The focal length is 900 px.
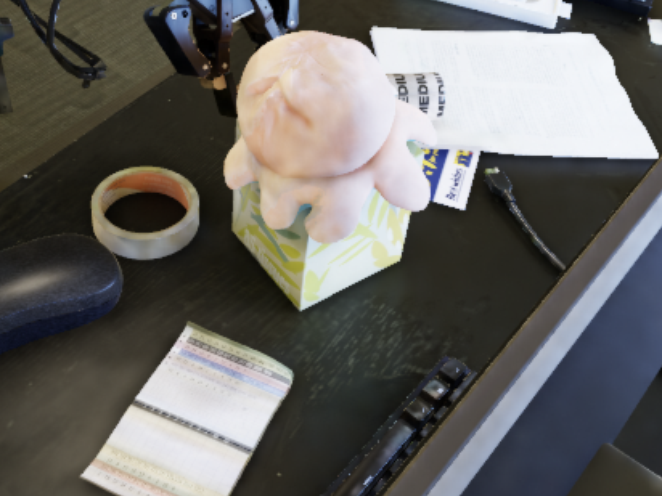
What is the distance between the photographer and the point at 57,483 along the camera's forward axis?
25.01 inches

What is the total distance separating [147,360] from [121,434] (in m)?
0.068

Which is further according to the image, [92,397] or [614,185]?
[614,185]

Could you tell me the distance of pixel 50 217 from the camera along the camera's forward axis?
80.4cm

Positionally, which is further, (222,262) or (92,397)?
(222,262)

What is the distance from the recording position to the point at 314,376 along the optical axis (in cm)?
71.8

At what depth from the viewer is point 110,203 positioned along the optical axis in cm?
81.9

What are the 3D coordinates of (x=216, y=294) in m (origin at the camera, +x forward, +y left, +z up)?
(0.764, 0.097, -0.039)

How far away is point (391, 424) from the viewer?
667 millimetres

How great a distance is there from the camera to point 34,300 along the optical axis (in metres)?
0.686

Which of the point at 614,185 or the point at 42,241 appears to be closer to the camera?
the point at 42,241

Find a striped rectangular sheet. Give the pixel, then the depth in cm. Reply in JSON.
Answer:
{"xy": [216, 410], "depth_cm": 68.3}

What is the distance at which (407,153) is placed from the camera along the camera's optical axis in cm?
66.6

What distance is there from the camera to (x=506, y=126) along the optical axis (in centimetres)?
95.9

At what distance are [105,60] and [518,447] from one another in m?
1.968

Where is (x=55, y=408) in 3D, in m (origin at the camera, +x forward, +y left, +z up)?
(0.675, 0.204, -0.118)

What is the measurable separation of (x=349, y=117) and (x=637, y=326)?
0.262 meters

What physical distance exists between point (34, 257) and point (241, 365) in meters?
0.183
